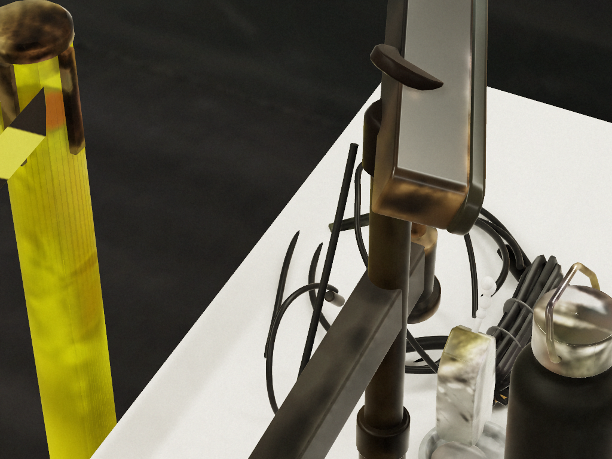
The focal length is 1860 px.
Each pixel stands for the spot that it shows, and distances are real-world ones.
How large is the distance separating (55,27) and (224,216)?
4.610 ft

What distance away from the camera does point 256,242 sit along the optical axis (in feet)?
8.918

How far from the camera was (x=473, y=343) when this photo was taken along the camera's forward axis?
1.320 metres

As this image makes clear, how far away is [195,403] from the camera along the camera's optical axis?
1439 mm

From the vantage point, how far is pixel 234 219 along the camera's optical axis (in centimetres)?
275.5

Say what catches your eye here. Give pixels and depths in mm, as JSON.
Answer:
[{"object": "mottled holder", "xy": [467, 383], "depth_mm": 1322}]

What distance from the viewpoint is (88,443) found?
5.383ft

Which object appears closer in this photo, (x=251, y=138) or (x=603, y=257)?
(x=603, y=257)

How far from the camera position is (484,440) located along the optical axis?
1.382 m

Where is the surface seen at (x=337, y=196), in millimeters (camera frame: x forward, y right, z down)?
(1617, 27, -28)

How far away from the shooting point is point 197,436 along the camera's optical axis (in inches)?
55.67

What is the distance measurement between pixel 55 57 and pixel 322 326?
0.309m

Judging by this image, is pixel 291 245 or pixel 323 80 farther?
pixel 323 80

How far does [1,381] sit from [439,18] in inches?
69.89

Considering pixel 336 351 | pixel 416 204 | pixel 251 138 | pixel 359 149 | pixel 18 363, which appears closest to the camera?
pixel 416 204

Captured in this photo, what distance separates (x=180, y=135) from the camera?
2900 mm

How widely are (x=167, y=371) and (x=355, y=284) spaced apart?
0.179 m

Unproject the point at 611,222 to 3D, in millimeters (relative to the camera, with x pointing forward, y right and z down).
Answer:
(1590, 261, -6)
